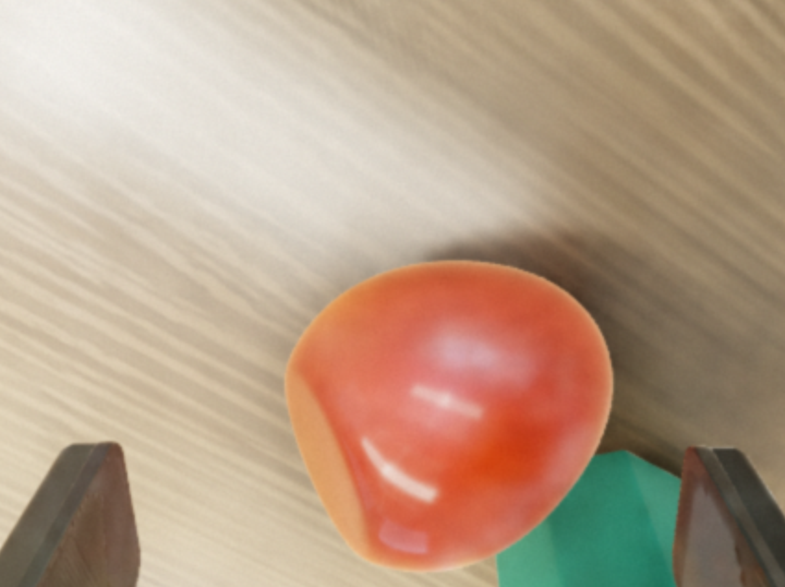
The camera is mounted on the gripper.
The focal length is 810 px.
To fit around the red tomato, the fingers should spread 2 in.
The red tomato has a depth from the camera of 4 in.
